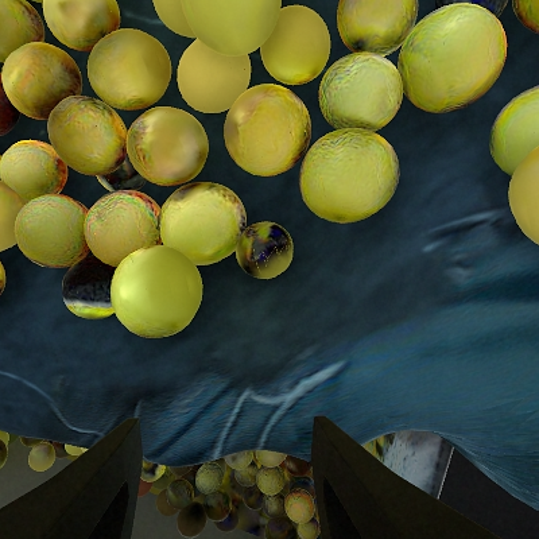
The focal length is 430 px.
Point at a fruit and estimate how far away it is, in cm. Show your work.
Pixel: (167, 289)
Edges: (156, 245), (156, 338)
Span in the image = 338 - 245 = 93 px
Real span ≈ 3.6 cm
Distance from the camera = focal length * real span / span in the image = 430 * 3.6 / 93 = 16.6 cm
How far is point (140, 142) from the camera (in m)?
0.163
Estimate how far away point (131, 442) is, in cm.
9.8
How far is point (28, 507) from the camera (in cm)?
6.4
